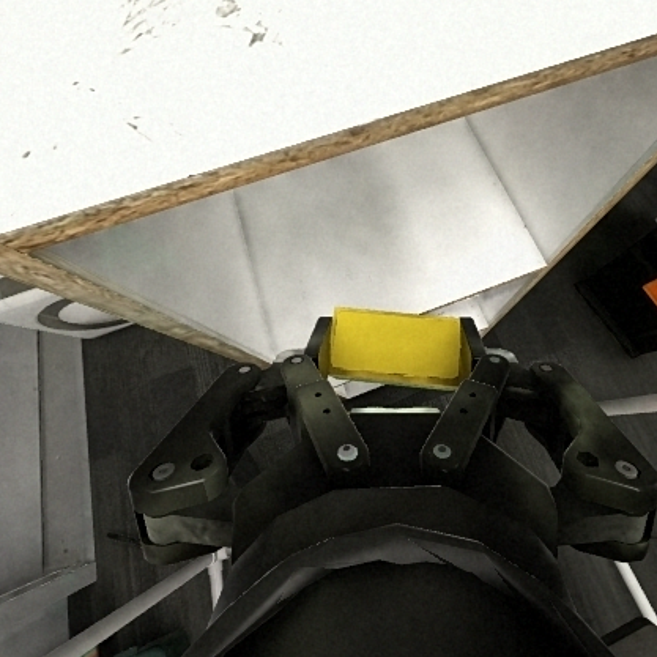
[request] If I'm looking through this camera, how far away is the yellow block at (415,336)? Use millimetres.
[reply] 193 mm or so.
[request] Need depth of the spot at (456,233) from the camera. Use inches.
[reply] 16.2 in from the camera.
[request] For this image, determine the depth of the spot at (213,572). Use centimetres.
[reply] Depth: 144.0 cm.
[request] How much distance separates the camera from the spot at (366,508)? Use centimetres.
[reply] Looks like 8.2 cm.
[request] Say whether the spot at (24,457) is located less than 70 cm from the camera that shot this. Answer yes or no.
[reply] no
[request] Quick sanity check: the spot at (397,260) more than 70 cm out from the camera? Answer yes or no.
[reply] no
